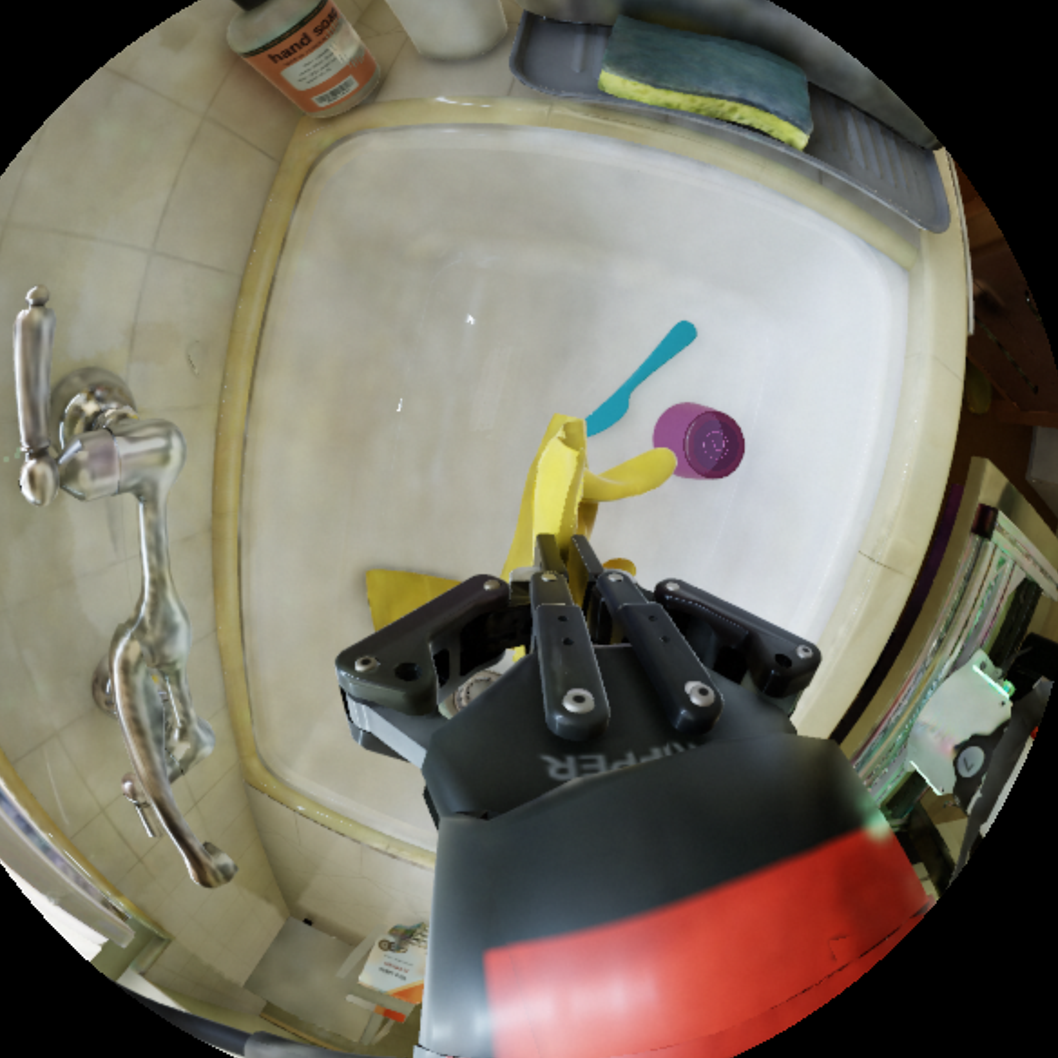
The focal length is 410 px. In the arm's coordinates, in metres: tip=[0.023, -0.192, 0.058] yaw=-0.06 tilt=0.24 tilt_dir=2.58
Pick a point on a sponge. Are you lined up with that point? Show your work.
Sponge: pixel (620, 80)
Spot straight below the gripper: (559, 540)
Offset right in the picture: about 0.028 m
Offset up in the picture: about 0.244 m
Picture right, in the arm's axes = (cos(yaw), sin(yaw)) = (cos(-0.06), sin(-0.06)) = (0.998, -0.060)
Picture up, in the arm's axes = (-sin(yaw), cos(yaw)) = (0.060, 0.998)
Move = offset right * picture right + offset up * picture up = 0.028 * (0.998, -0.060) + 0.244 * (0.060, 0.998) = (0.043, 0.242) m
Target = tip + move = (0.023, -0.192) + (0.043, 0.242) = (0.066, 0.050) m
Distance to move = sqrt(0.043^2 + 0.242^2) = 0.246 m
Lined up (within 0.02 m)? 0.246 >= 0.02, so no
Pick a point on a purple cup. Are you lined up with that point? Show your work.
Purple cup: pixel (687, 432)
Spot straight below the gripper: (559, 540)
Offset right in the picture: about 0.097 m
Offset up in the picture: about 0.057 m
Picture right, in the arm's axes = (cos(yaw), sin(yaw)) = (cos(-0.06), sin(-0.06)) = (0.998, -0.060)
Picture up, in the arm's axes = (-sin(yaw), cos(yaw)) = (0.060, 0.998)
Move = offset right * picture right + offset up * picture up = 0.097 * (0.998, -0.060) + 0.057 * (0.060, 0.998) = (0.100, 0.051) m
Target = tip + move = (0.023, -0.192) + (0.100, 0.051) = (0.123, -0.141) m
Distance to move = sqrt(0.100^2 + 0.051^2) = 0.112 m
Lined up (within 0.02 m)? 0.112 >= 0.02, so no
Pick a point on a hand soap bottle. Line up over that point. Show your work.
Hand soap bottle: pixel (337, 84)
Spot straight below the gripper: (559, 540)
Offset right in the picture: about -0.159 m
Offset up in the picture: about 0.319 m
Picture right, in the arm's axes = (cos(yaw), sin(yaw)) = (cos(-0.06), sin(-0.06)) = (0.998, -0.060)
Picture up, in the arm's axes = (-sin(yaw), cos(yaw)) = (0.060, 0.998)
Move = offset right * picture right + offset up * picture up = -0.159 * (0.998, -0.060) + 0.319 * (0.060, 0.998) = (-0.140, 0.328) m
Target = tip + move = (0.023, -0.192) + (-0.140, 0.328) = (-0.117, 0.136) m
Distance to move = sqrt((-0.140)^2 + 0.328^2) = 0.357 m
Lined up before the move (within 0.02 m)? 0.357 >= 0.02, so no
